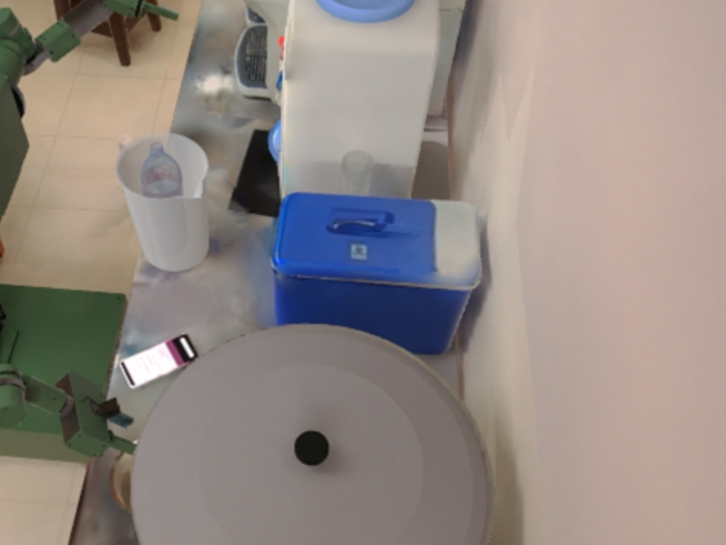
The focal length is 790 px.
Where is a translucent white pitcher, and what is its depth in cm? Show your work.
Location: (183, 238)
Opposite edges: (161, 132), (161, 270)
Span in the image = 270 - 132 = 138 px
Real span ≈ 31.5 cm
Depth = focal length * real span / span in the image = 790 * 31.5 / 138 = 180.3 cm
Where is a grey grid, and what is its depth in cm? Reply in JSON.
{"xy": [247, 34], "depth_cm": 222.0}
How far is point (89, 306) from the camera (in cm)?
251.8
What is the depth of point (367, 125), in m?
1.73
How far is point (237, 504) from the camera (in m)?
1.09
